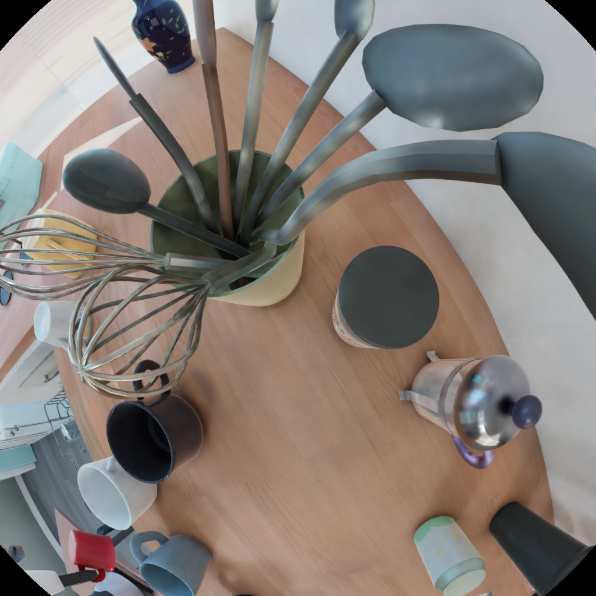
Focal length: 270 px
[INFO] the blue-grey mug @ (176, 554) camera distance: 21.6 centimetres
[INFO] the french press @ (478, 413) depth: 13.8 centimetres
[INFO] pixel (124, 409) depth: 24.5 centimetres
